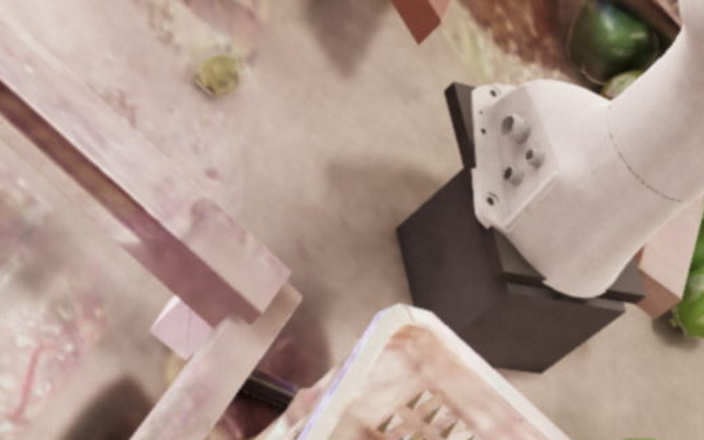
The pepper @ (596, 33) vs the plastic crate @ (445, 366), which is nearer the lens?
The plastic crate.
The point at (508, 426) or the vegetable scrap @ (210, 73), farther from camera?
The vegetable scrap @ (210, 73) is further away.
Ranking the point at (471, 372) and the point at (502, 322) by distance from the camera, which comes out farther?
The point at (502, 322).
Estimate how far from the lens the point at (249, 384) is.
It's about 149 centimetres away.
